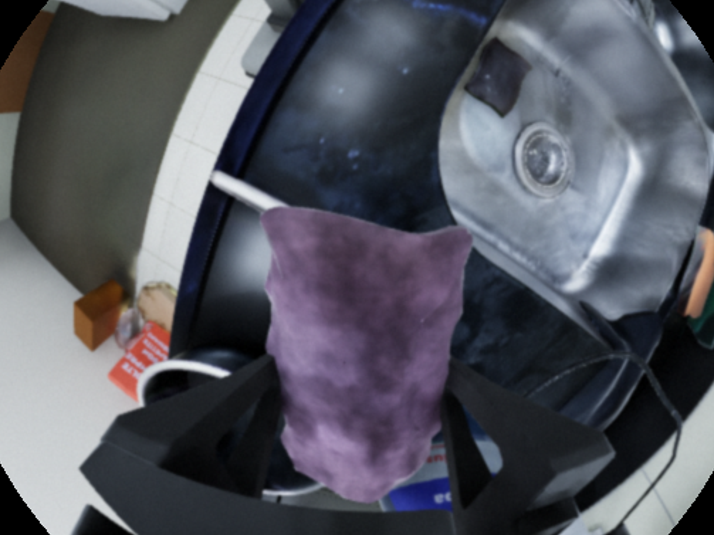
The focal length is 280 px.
1. camera to pixel 666,268 distance pls
(A) 13 inches
(B) 9 inches
(C) 18 inches
B
2. Which is nearest the camera out of the steel drain strainer @ 541,165 and the orange-brown box @ 90,324?
(A) the steel drain strainer
(B) the orange-brown box
A
3. Say which is more distant from the camera: the dark scouring sponge @ 489,78 or the black cord @ 605,356.
(A) the black cord
(B) the dark scouring sponge
B
4. Of pixel 503,294 and the cleaning brush @ 234,188, is the latter farther from the camera?
(A) No
(B) Yes
A
